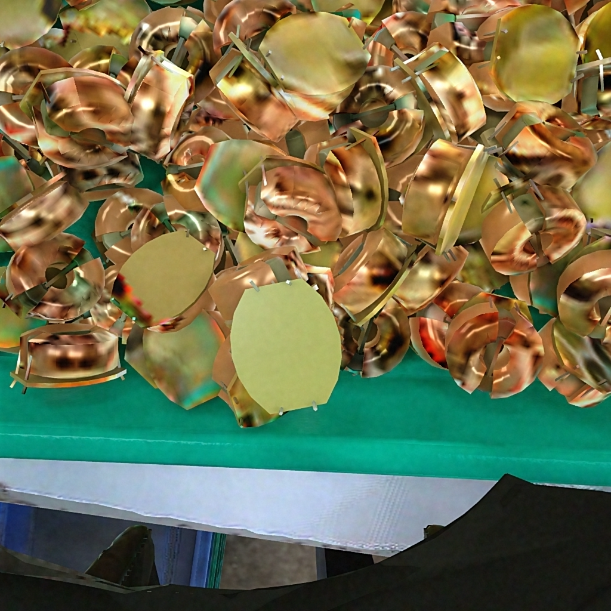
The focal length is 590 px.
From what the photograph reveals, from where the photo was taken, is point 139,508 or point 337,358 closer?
point 337,358

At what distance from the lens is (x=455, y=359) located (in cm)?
18.7

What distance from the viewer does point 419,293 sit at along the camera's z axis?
188mm

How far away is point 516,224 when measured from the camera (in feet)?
0.558

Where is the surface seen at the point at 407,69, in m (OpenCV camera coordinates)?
(0.030, -0.070, 0.174)

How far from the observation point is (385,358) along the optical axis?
0.196 meters

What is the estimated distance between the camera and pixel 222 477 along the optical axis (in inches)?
9.11

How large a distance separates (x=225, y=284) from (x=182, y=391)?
42 millimetres

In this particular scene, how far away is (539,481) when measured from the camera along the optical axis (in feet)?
0.581

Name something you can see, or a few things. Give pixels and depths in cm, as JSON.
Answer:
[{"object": "coil", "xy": [270, 347], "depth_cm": 15.0}]

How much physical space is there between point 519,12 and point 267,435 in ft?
0.469

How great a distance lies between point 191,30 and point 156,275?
0.262 ft

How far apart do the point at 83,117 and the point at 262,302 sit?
7.7 centimetres

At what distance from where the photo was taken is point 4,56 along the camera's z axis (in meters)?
0.181

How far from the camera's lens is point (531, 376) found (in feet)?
0.609

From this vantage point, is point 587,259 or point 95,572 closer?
point 95,572

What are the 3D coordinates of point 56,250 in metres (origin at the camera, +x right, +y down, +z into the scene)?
(-0.083, -0.018, 0.196)

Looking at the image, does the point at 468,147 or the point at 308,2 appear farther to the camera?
the point at 308,2
